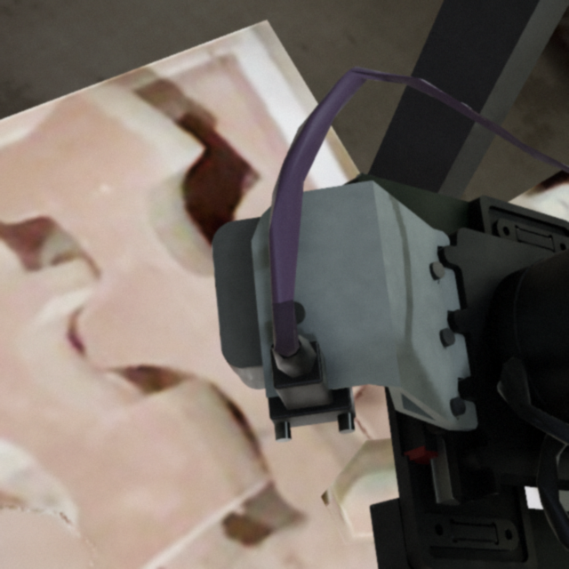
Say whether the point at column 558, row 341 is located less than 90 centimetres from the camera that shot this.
Yes.

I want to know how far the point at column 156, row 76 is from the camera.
Along the camera's viewing axis, the point at column 156, row 76 is 57.3 centimetres out.

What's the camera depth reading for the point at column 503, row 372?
The distance from the camera to the point at column 503, row 372 is 38.1 centimetres.

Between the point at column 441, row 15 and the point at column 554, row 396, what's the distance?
The vector from the point at column 441, row 15 to the point at column 554, row 396 has a length of 32.1 centimetres.

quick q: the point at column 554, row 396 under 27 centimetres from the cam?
No.

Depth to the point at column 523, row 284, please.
Looking through the camera, the point at column 523, row 284 is about 40.5 centimetres away.

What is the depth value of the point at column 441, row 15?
The image puts the point at column 441, row 15 at a depth of 67.1 centimetres.

